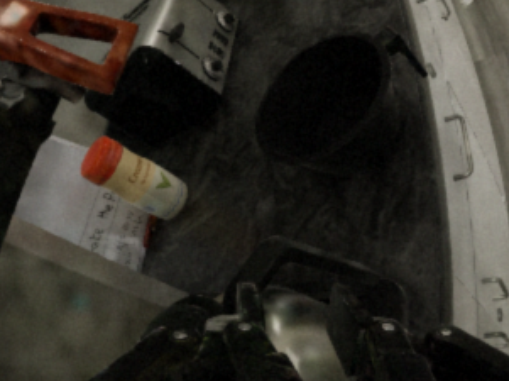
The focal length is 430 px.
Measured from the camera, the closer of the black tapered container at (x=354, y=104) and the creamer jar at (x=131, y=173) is the black tapered container.
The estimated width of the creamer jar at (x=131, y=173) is 7.5 cm.
